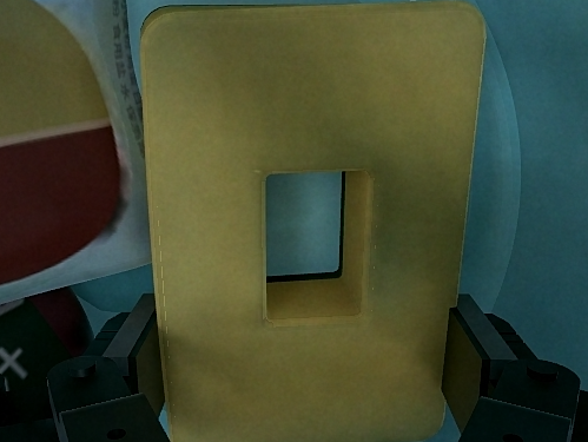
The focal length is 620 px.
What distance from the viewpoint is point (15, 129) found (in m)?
0.11

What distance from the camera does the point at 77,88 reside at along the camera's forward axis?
11.9 centimetres

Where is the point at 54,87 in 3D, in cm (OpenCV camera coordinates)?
(-4.5, -2.5, 11.5)

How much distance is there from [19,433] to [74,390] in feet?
0.04

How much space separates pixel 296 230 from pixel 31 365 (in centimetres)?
6.8

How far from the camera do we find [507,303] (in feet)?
0.51

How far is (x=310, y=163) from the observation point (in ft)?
0.40

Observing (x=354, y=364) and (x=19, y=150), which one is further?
(x=354, y=364)

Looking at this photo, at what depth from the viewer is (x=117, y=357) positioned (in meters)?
0.12

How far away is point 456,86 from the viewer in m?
0.12

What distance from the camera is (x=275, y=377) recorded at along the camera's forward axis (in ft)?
0.46

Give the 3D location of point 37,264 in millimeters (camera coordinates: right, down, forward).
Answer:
(-48, 8, 114)

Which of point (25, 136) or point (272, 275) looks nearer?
point (25, 136)

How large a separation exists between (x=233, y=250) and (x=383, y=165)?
0.04m

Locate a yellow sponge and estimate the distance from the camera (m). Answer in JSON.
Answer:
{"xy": [383, 349], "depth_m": 0.141}

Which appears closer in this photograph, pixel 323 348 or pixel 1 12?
pixel 1 12

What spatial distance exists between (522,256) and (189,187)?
84mm

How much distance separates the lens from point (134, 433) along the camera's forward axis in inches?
3.19
